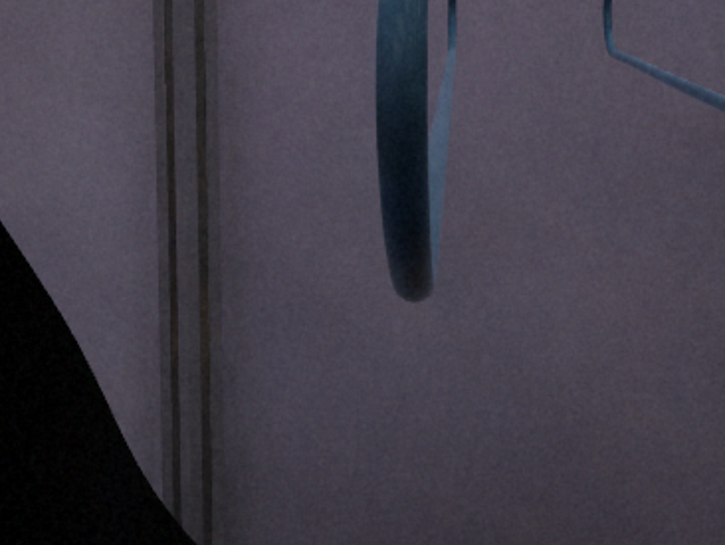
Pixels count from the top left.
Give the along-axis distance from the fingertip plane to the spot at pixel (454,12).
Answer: 15.0 inches more.
